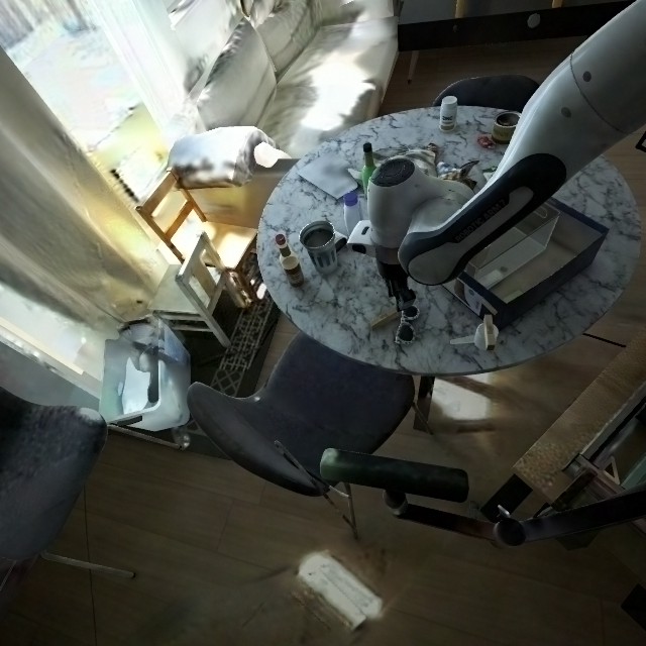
Depth ordering question: the point at (416, 270) in front of the chair located at (44, 450) relative to the camera?
A) No B) Yes
Answer: B)
What is the distance between the camera and the point at (326, 142)?
A) 4.8 feet B) 10.3 feet C) 3.2 feet D) 7.0 feet
Answer: A)
Estimate the camera's range to the point at (512, 78).
A) 8.3 feet B) 4.5 feet
Answer: B)
Is the point at (451, 347) located more distant from the camera compared to the point at (50, 434)?
A) No B) Yes
Answer: A)
In this picture, how far from the camera is the point at (153, 362)?
A) 3.5 feet B) 5.9 feet
Answer: B)
